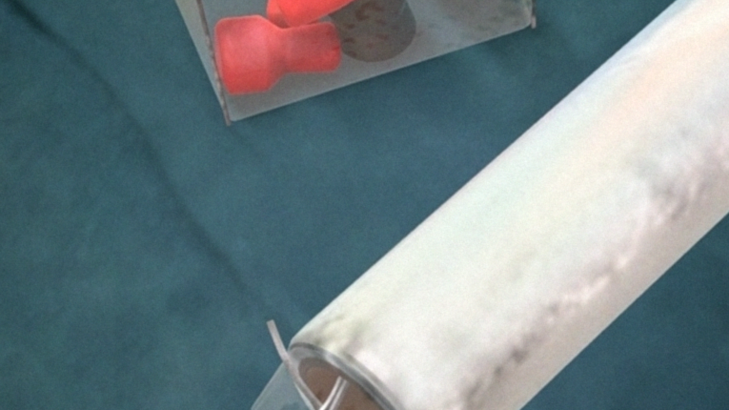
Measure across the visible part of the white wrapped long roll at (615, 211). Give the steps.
Actual size ≈ 3.6 cm
Opposite edges: (541, 119), (664, 272)
Size in the image = sqrt((664 - 541)^2 + (272 - 119)^2) = 196 px
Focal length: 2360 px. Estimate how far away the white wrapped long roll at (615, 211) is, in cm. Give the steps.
Depth = focal length * actual size / size in the image = 2360 * 3.6 / 196 = 43.3 cm
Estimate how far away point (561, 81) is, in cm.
57.3
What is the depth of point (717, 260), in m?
0.55
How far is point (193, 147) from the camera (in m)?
0.56
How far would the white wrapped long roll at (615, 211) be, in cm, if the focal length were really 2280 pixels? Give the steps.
Depth = focal length * actual size / size in the image = 2280 * 3.6 / 196 = 41.9 cm
